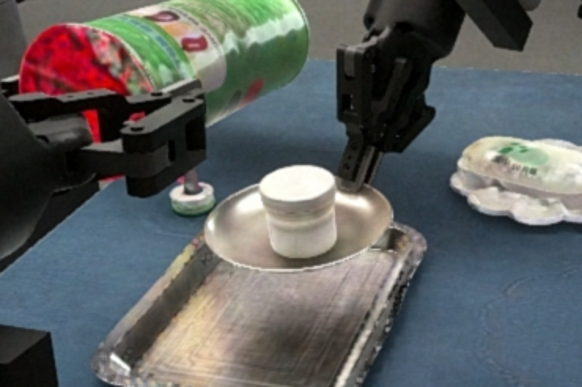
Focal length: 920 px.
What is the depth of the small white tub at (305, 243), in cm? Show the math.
Real size: about 4.7 cm
Opposite edges: (268, 233), (335, 225)
Apparent size = sqrt((335 - 268)^2 + (233 - 225)^2) = 67 px
Distance from the camera = focal length * real size / apparent size = 920 * 4.7 / 67 = 64.5 cm
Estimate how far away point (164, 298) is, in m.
0.686
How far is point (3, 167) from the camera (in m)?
0.308
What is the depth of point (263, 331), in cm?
66.7
